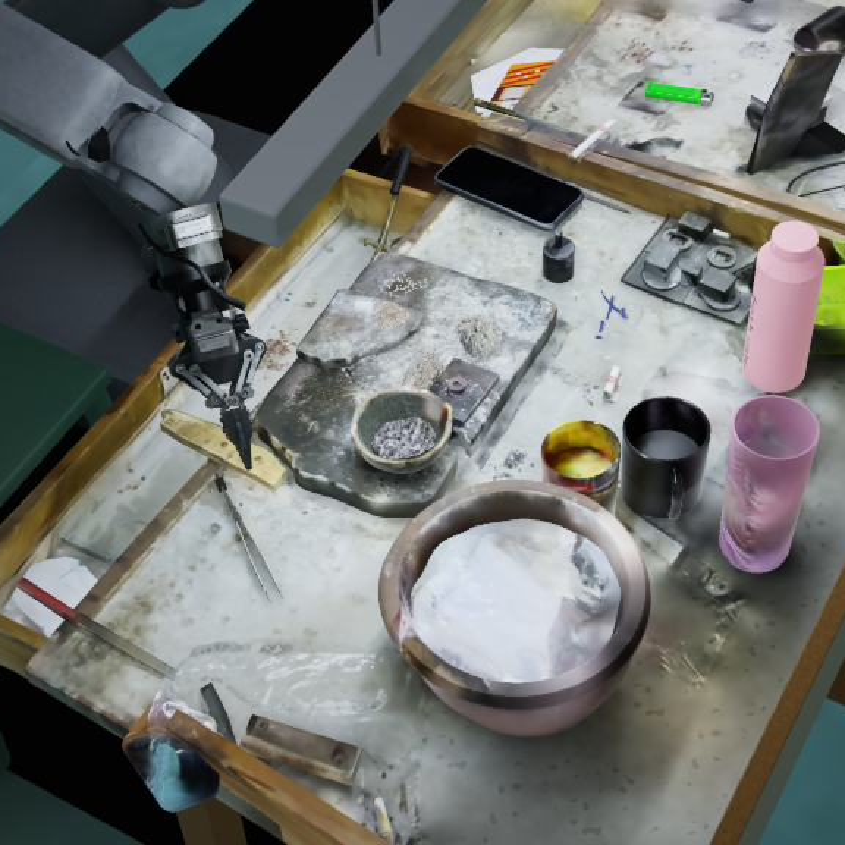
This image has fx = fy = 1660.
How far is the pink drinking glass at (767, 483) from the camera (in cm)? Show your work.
True size ≈ 7.0 cm
Opposite edges: (724, 478), (805, 488)
Size in the image = sqrt((805 - 724)^2 + (488 - 478)^2) = 82 px
Distance from the camera = focal length * true size / size in the image = 1660 * 7.0 / 82 = 141.7 cm
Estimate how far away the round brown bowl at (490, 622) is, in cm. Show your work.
True size ≈ 23.0 cm
Opposite edges: (426, 507), (613, 693)
Size in the image = sqrt((613 - 426)^2 + (693 - 507)^2) = 264 px
Distance from the camera = focal length * true size / size in the image = 1660 * 23.0 / 264 = 144.6 cm
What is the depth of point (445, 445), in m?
1.573
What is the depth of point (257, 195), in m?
1.051
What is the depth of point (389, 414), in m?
1.628
